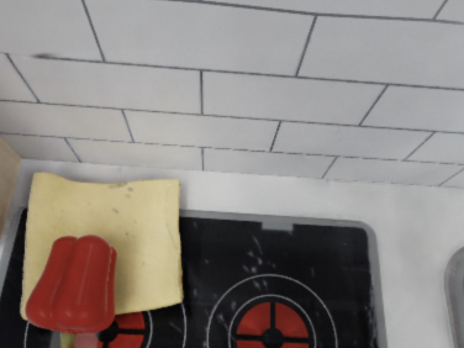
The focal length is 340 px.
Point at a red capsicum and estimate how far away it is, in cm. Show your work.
Position in the image: (90, 269)
Edge pixels: (60, 331), (102, 238)
Span in pixels = √((102 - 60)² + (331 - 238)²) = 102 px
Real span ≈ 5.8 cm
Distance from the camera = focal length · real span / span in pixels = 340 · 5.8 / 102 = 19.3 cm
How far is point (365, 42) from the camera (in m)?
0.157
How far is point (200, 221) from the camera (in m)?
0.263
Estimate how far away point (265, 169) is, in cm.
27.6
